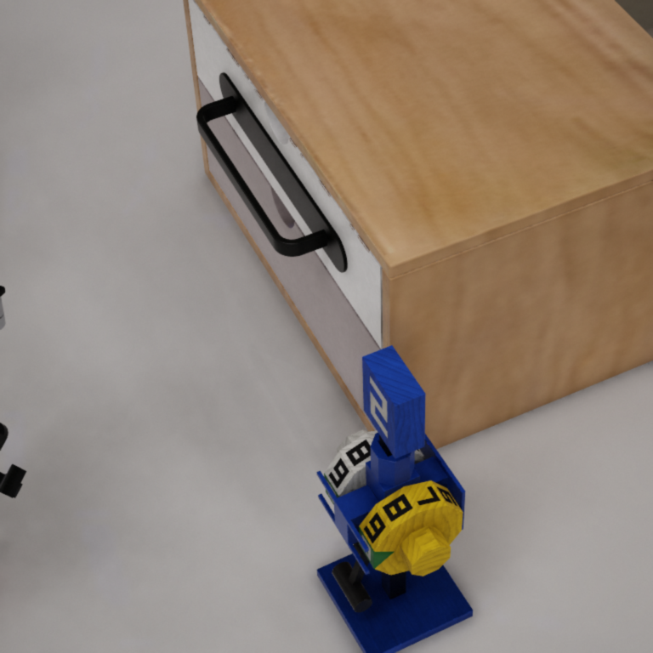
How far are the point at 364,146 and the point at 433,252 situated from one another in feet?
0.343

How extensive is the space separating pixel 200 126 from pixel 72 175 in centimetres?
23.8

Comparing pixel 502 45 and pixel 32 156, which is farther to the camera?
pixel 32 156

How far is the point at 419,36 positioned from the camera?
109.8 cm

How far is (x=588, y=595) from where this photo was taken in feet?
3.381

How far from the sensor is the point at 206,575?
1.052 metres

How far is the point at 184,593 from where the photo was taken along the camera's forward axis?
1043 millimetres

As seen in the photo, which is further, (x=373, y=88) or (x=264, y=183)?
(x=264, y=183)

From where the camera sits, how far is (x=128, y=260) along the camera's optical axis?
4.105ft

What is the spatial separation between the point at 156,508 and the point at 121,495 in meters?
0.029

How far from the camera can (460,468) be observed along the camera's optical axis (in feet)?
3.618

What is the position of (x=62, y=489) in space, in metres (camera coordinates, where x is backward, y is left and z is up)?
(-1.103, 0.186, -0.115)

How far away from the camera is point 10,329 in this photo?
3.958 ft

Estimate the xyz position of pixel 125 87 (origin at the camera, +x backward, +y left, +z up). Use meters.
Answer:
(-1.395, 0.179, 0.214)

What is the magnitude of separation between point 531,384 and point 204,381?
24.3 cm

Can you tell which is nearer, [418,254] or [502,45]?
[418,254]

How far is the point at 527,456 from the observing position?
1.108 metres
